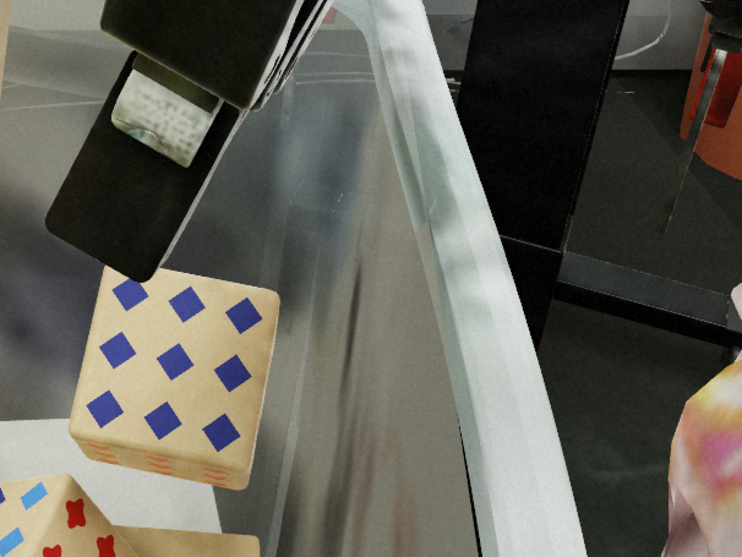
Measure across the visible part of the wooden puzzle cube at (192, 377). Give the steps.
Physical size ≈ 5.5 cm
Edge pixels: (84, 356), (265, 392)
Apparent size = sqrt((265 - 84)^2 + (392 - 356)^2) = 185 px
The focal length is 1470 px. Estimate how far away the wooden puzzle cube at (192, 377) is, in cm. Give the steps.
Depth = focal length * physical size / apparent size = 1470 * 5.5 / 185 = 43.7 cm
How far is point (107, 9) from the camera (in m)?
0.222
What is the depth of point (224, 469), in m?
0.432
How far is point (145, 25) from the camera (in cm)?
22.1
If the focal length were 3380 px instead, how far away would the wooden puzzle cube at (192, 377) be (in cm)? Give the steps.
Depth = focal length * physical size / apparent size = 3380 * 5.5 / 185 = 100.5 cm
